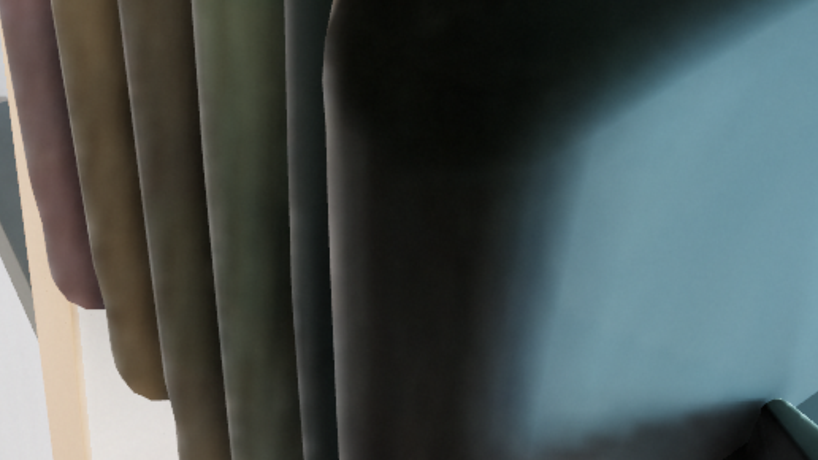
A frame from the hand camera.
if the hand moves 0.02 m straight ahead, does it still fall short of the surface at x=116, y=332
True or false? True
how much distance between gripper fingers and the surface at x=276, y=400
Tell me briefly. The distance separating the surface at x=276, y=400 from the fingertips is 0.010 m.
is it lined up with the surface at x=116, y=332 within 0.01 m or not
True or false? False
